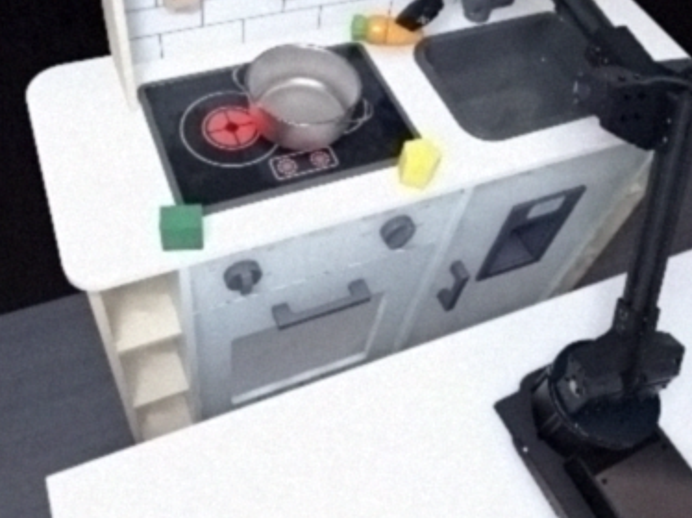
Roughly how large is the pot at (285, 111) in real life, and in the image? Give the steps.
Physical size ≈ 12.4 cm
Edge pixels: (251, 120), (355, 68)
Size in pixels = √((355 - 251)² + (120 - 68)²) = 116 px
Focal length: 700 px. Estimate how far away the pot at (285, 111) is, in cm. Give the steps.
Distance = focal length × physical size / size in pixels = 700 × 12.4 / 116 = 74.8 cm
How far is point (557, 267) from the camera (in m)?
1.09
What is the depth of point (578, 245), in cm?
105.1
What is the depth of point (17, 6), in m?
1.50
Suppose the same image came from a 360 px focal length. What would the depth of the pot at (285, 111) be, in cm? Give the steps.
Distance = focal length × physical size / size in pixels = 360 × 12.4 / 116 = 38.5 cm
